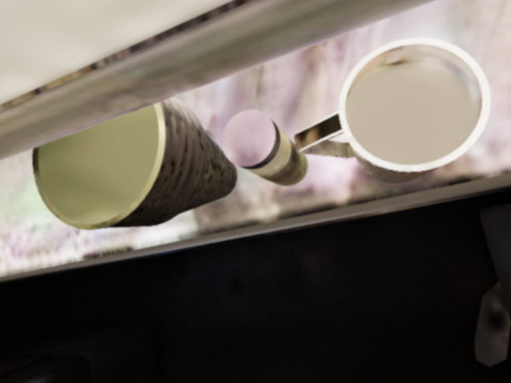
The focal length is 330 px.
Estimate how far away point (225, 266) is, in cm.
126.4
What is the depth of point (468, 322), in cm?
97.6
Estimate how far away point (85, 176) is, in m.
0.219
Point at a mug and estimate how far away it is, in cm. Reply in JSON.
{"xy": [392, 139], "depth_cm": 26.9}
